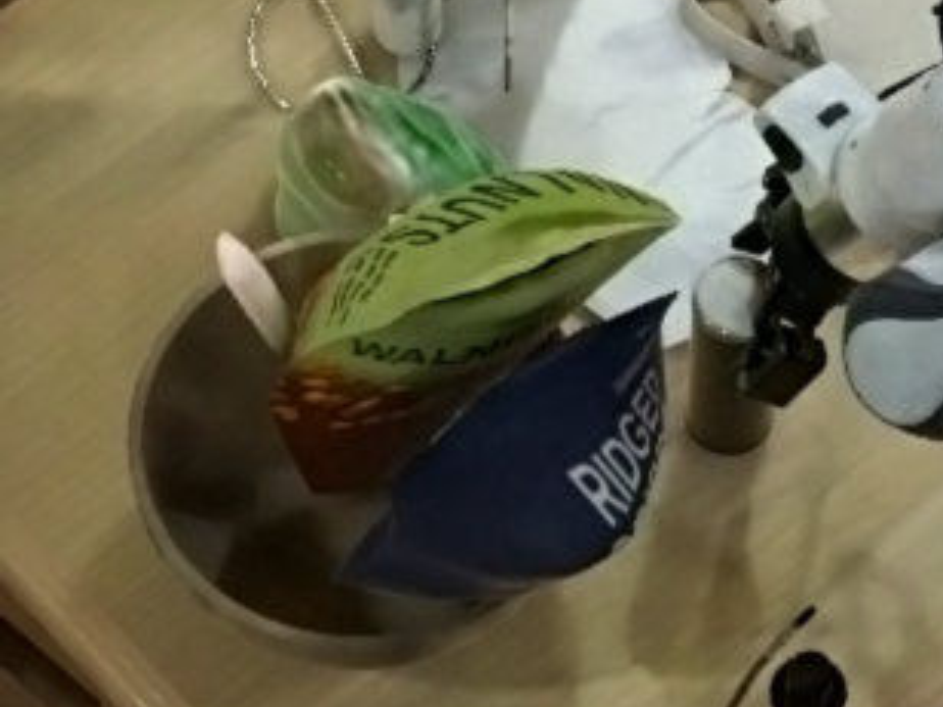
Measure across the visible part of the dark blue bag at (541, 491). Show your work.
True size: about 12.0 cm
Edge pixels: (477, 395), (591, 565)
Size in the image = sqrt((591 - 477)^2 + (565 - 395)^2) = 205 px
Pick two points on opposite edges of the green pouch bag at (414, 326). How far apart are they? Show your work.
True size: about 24.8 cm
Edge pixels: (285, 441), (586, 174)
Size in the image = sqrt((586 - 285)^2 + (441 - 174)^2) = 402 px
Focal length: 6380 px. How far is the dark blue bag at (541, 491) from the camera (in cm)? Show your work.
Distance = focal length * true size / size in the image = 6380 * 12.0 / 205 = 373.5 cm
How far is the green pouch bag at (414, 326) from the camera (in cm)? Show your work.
Distance = focal length * true size / size in the image = 6380 * 24.8 / 402 = 393.6 cm
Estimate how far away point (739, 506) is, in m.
3.952
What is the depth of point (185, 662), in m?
3.878
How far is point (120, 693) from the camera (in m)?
3.873
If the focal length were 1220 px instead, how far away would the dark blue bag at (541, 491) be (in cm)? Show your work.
Distance = focal length * true size / size in the image = 1220 * 12.0 / 205 = 71.4 cm
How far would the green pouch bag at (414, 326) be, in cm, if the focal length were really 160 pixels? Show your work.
Distance = focal length * true size / size in the image = 160 * 24.8 / 402 = 9.9 cm
